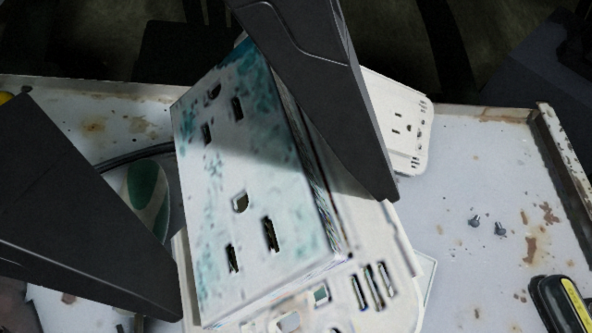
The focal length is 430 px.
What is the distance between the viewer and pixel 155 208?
25.6 centimetres

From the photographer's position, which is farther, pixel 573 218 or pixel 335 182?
pixel 573 218

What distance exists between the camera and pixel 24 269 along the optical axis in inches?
3.80

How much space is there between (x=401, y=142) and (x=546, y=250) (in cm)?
13.2

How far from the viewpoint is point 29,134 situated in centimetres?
11.2

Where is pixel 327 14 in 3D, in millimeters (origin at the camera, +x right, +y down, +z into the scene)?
(5, -22, 62)

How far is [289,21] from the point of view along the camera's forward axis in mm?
63

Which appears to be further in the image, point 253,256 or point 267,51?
point 253,256

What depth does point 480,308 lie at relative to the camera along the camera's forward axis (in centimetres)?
28.2

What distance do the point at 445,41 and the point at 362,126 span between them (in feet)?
1.609

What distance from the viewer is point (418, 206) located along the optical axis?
0.319 meters

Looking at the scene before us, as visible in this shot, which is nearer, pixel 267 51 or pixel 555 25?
pixel 267 51

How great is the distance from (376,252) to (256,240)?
0.028m

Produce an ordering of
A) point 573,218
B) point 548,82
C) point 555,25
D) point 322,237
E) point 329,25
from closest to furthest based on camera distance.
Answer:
1. point 329,25
2. point 322,237
3. point 573,218
4. point 548,82
5. point 555,25

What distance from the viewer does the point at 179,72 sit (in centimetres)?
68.1

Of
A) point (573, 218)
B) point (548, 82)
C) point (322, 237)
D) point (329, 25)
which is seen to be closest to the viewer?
point (329, 25)

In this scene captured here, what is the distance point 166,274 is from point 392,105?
9.10 inches

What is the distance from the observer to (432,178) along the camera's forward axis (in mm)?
335

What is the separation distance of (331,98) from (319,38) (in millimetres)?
11

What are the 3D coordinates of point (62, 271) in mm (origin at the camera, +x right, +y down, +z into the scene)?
(-53, 24, 98)

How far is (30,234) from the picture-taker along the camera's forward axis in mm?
96

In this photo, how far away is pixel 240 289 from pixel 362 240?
1.21 inches

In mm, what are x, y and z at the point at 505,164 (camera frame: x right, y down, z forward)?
(172, -2, 353)
